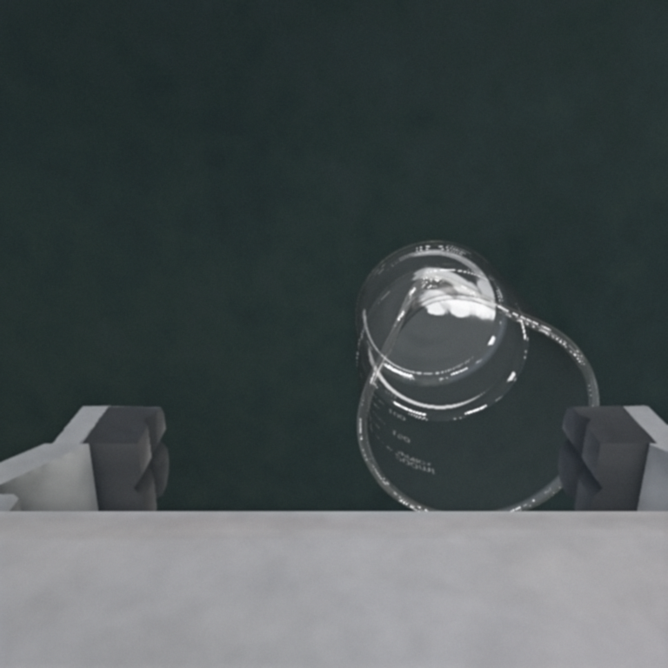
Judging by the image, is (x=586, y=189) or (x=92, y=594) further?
(x=586, y=189)

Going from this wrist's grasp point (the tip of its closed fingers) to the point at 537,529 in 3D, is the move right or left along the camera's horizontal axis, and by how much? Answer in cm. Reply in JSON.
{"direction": "right", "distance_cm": 1.7}

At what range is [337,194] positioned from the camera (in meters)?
0.26

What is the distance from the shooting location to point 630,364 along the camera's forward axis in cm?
28.7

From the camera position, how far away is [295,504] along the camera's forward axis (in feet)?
1.02

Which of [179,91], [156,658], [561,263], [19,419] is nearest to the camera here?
[156,658]

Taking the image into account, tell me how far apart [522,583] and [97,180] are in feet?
0.79

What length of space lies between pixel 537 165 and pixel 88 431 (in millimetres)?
206

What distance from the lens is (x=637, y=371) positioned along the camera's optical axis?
288mm

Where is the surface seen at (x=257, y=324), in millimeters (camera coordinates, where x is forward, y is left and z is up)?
(281, 32, 4)

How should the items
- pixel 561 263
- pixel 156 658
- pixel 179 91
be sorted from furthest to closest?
pixel 561 263, pixel 179 91, pixel 156 658

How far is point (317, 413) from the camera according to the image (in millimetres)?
295

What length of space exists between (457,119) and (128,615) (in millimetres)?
229

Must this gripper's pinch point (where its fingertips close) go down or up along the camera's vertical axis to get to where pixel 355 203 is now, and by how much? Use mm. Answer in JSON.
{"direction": "up", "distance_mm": 72}

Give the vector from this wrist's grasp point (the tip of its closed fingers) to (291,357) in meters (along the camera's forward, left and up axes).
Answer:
(0.153, 0.024, 0.010)

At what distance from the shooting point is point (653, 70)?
24.7 centimetres

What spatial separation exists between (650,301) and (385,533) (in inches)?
9.55

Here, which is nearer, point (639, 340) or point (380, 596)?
point (380, 596)

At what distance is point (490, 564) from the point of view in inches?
2.73

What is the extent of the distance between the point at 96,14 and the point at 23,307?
0.394ft

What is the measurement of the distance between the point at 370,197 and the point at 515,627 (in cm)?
21.7

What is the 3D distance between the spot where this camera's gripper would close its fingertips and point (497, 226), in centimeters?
16.0

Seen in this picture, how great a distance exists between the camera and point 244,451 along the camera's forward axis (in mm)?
302

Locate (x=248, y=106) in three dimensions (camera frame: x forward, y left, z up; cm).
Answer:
(25.1, 3.3, 8.6)

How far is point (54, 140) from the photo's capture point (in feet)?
0.84

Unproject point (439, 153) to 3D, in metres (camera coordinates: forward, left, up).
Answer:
(0.257, -0.041, 0.070)

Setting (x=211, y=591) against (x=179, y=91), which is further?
(x=179, y=91)
